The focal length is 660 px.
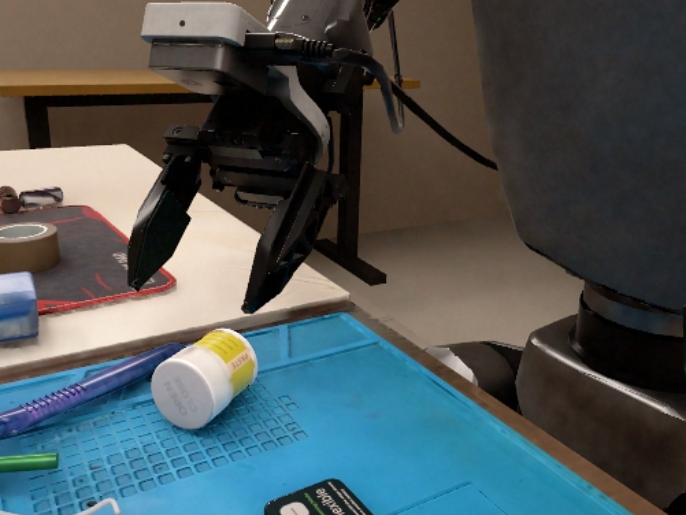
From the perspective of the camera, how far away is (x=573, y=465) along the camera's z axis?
0.295 meters

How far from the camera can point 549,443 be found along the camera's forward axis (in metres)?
0.310

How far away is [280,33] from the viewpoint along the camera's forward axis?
0.345 meters

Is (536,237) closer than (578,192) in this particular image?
No

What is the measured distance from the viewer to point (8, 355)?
1.172ft

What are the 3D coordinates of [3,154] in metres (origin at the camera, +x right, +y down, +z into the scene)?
(-0.460, -0.140, 0.884)

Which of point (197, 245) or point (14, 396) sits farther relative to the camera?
point (197, 245)

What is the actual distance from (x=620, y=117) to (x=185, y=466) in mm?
243

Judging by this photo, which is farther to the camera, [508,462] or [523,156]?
[523,156]

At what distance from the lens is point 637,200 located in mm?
304

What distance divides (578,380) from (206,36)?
279mm

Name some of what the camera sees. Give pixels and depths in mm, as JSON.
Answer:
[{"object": "tape roll", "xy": [40, 240], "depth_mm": 458}, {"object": "purple toothbrush", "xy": [48, 406], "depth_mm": 297}, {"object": "flux jar", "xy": [225, 345], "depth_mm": 317}]

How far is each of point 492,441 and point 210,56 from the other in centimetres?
21.3

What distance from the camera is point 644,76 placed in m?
0.271

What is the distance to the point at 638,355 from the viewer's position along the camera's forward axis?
36.3 cm

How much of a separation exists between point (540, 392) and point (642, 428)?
67mm

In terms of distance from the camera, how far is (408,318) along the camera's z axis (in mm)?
2212

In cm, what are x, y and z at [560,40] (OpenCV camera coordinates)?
(10.0, -9.9, 29.7)
